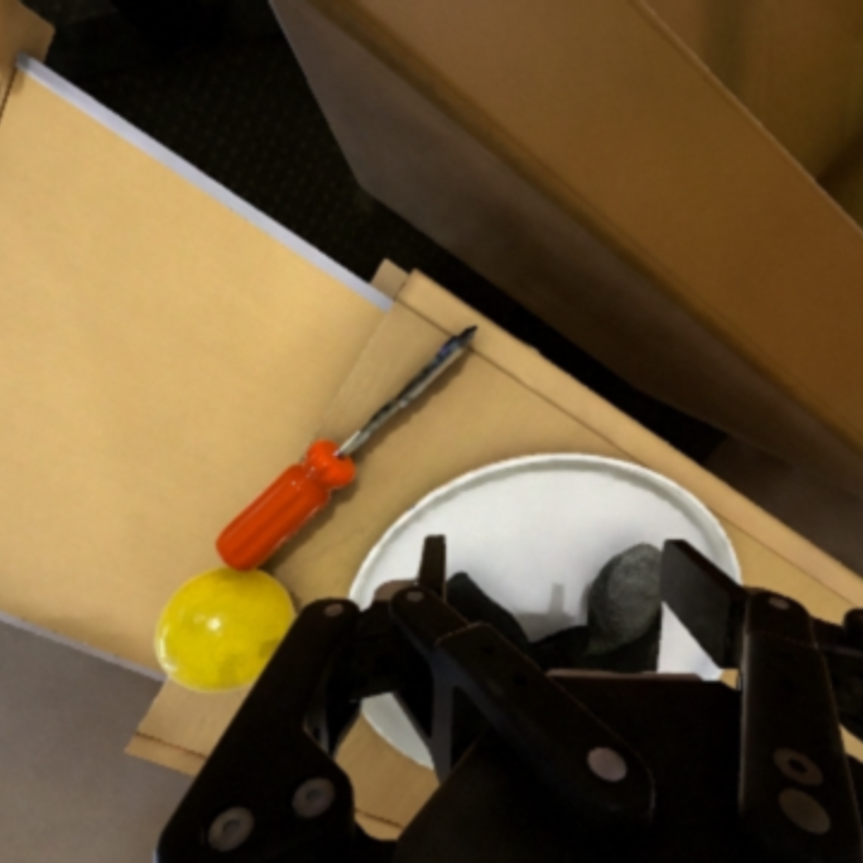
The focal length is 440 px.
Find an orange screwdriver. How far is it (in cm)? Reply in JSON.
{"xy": [252, 535], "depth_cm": 24.2}
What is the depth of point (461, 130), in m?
0.256
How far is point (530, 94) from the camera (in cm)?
23.9
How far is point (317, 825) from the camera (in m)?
0.056
